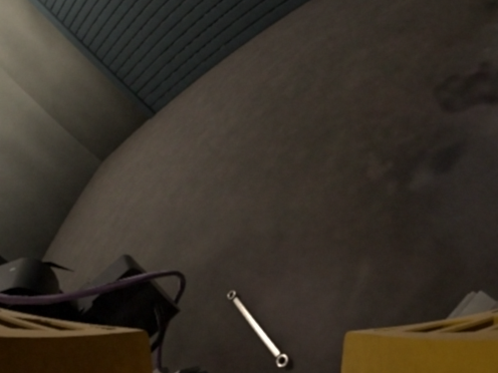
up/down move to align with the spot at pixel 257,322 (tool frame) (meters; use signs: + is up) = -0.134
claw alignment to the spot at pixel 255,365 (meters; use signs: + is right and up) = 0.006, -0.177
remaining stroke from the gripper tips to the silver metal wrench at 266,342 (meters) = 0.285
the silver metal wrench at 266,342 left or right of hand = right
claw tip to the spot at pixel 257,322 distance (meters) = 0.350
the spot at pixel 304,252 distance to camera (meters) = 0.405
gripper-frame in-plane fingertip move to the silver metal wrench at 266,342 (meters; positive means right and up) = 0.019, -0.146
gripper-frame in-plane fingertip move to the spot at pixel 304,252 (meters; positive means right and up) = 0.075, -0.040
